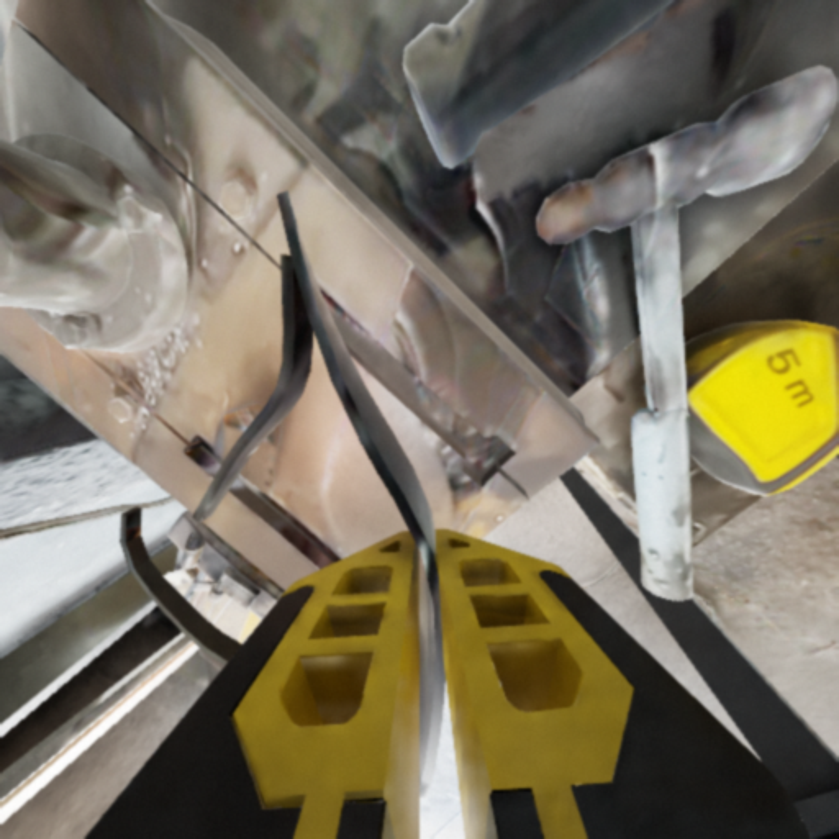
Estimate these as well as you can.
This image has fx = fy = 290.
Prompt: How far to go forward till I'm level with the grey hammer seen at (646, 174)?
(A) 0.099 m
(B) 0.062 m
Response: (B)

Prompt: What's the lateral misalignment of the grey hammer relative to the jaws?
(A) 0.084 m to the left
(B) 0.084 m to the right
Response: (B)

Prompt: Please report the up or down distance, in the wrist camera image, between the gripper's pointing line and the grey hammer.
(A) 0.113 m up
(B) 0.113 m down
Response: (A)

